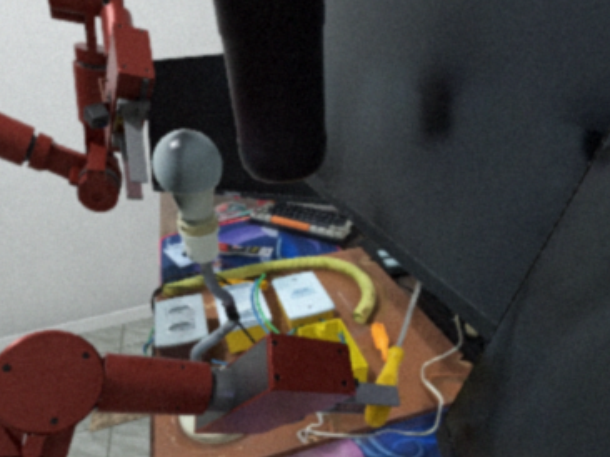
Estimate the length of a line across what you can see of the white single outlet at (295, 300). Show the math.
Physical size ≈ 8.1 cm
Opposite edges: (278, 305), (327, 293)
Apparent size = √((327 − 278)² + (305 − 293)²) = 50 px
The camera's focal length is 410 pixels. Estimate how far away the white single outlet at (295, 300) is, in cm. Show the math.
Distance = focal length × physical size ÷ apparent size = 410 × 8.1 ÷ 50 = 66.4 cm
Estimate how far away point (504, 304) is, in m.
0.34
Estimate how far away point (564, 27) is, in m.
0.27
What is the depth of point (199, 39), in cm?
156.5
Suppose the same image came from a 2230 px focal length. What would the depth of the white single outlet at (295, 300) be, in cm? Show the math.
Distance = focal length × physical size ÷ apparent size = 2230 × 8.1 ÷ 50 = 361.3 cm
